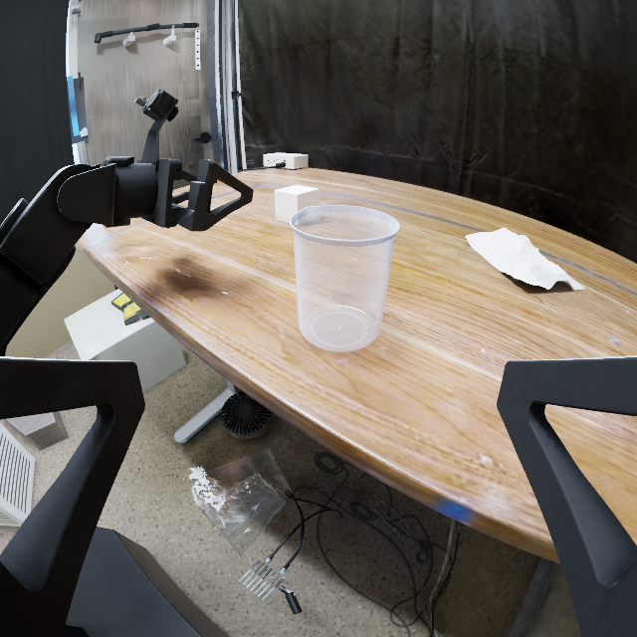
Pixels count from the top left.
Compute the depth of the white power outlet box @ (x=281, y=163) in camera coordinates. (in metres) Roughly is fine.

Depth: 0.89m.

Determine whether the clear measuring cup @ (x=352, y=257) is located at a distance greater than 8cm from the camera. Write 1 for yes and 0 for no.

1

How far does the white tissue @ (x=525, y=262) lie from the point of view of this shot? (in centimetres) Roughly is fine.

Around 35cm.

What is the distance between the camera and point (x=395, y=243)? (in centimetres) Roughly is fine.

That's 42cm.

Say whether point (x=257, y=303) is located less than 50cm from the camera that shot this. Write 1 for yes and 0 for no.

1

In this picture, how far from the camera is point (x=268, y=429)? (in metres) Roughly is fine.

1.15m from the camera.

